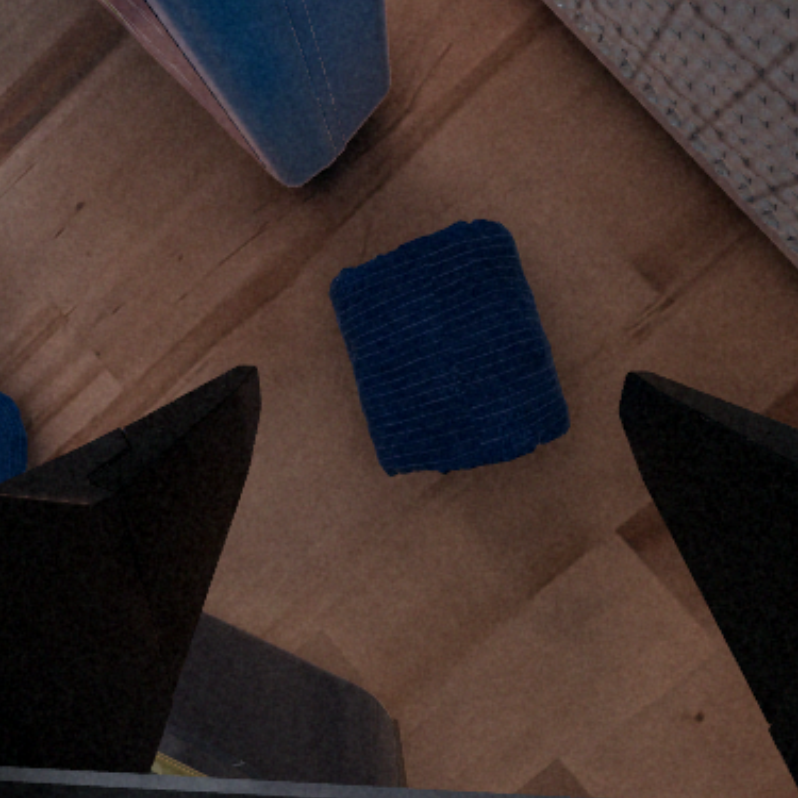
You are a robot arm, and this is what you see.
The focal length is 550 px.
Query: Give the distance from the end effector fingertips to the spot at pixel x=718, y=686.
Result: approx 5.2in
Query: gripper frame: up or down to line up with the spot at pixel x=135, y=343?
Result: down
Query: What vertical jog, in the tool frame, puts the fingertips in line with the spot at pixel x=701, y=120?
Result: 1.9in up
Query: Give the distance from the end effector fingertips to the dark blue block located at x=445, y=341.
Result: approx 0.6in
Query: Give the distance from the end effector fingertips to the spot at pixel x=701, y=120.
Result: approx 4.2in
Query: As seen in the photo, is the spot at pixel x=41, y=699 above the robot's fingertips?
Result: no
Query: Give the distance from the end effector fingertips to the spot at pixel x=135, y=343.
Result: approx 4.4in
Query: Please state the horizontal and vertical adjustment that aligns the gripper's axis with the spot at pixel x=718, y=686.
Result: 3.5in right / 3.9in down
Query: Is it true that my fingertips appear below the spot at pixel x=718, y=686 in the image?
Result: no
